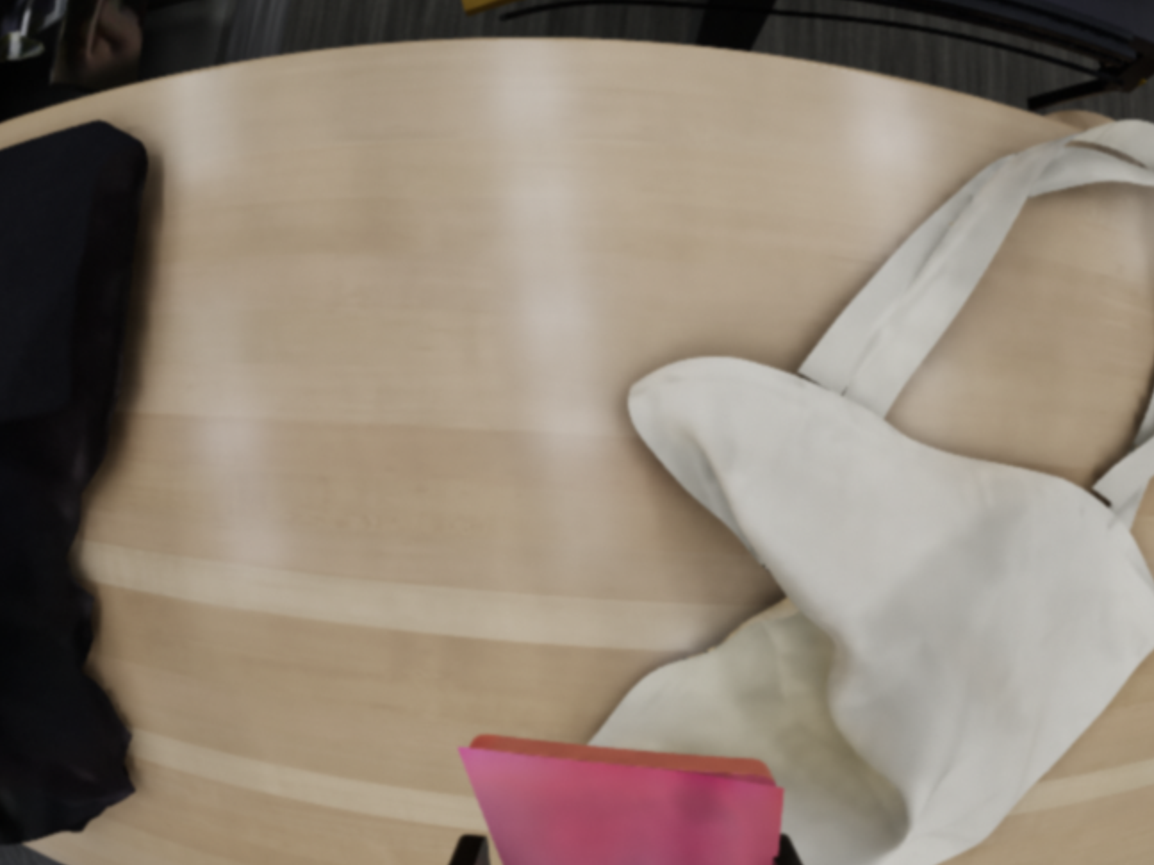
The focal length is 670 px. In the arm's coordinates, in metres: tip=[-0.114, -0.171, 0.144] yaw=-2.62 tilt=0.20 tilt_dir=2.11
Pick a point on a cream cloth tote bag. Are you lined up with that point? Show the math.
Cream cloth tote bag: at (1047, 605)
Spot straight below the gripper: (621, 591)
Offset right in the picture ~ 0.211 m
Offset up in the picture ~ -0.002 m
Picture right, in the arm's axes = (cos(yaw), sin(yaw)) = (cos(-2.62), sin(-2.62)) = (-0.867, -0.498)
Picture up, in the arm's axes = (-sin(yaw), cos(yaw)) = (0.498, -0.867)
Move = offset right * picture right + offset up * picture up = 0.211 * (-0.867, -0.498) + (-0.002) * (0.498, -0.867) = (-0.184, -0.103) m
Goal = tip + move = (-0.114, -0.171) + (-0.184, -0.103) = (-0.298, -0.274) m
Distance to move = sqrt((-0.184)**2 + (-0.103)**2) = 0.211 m
Lined up (within 0.02 m)? 0.211 >= 0.02, so no
